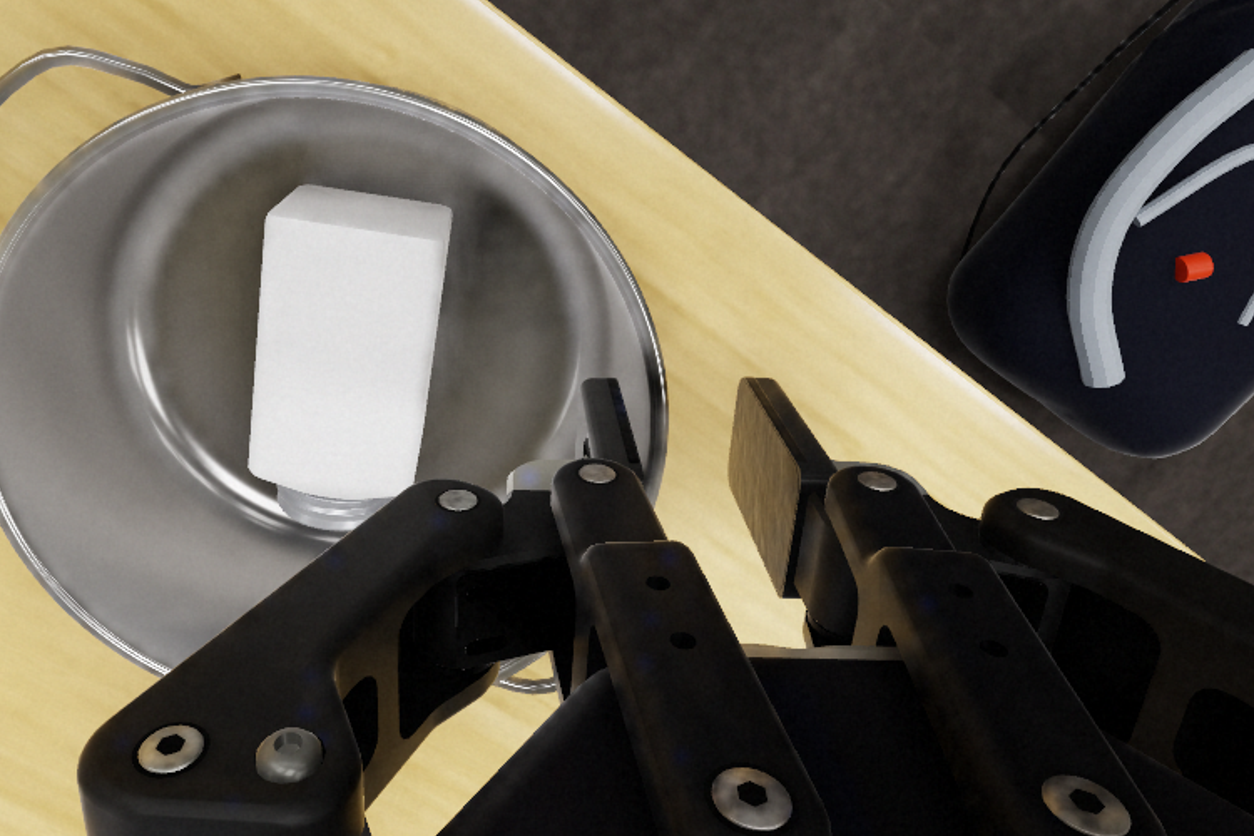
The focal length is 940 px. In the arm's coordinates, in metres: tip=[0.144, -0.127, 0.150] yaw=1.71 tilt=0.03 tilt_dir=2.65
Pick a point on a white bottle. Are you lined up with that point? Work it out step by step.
White bottle: pixel (367, 265)
Spot straight below the gripper: (632, 336)
Gap right in the picture ≈ -0.056 m
Gap up in the picture ≈ 0.025 m
Picture right, in the arm's axes = (cos(yaw), sin(yaw)) = (cos(1.71), sin(1.71)) = (-0.139, 0.990)
Picture up, in the arm's axes = (-sin(yaw), cos(yaw)) = (-0.990, -0.139)
Move = gap right · picture right + gap up · picture up = -0.056 · (-0.139, 0.990) + 0.025 · (-0.990, -0.139) = (-0.017, -0.059) m
New position = tip + move = (0.144, -0.127) + (-0.017, -0.059) = (0.127, -0.186) m
Distance to move = √((-0.017)² + (-0.059)²) = 0.061 m
Lined up (within 0.02 m)? 0.061 ≥ 0.02, so no
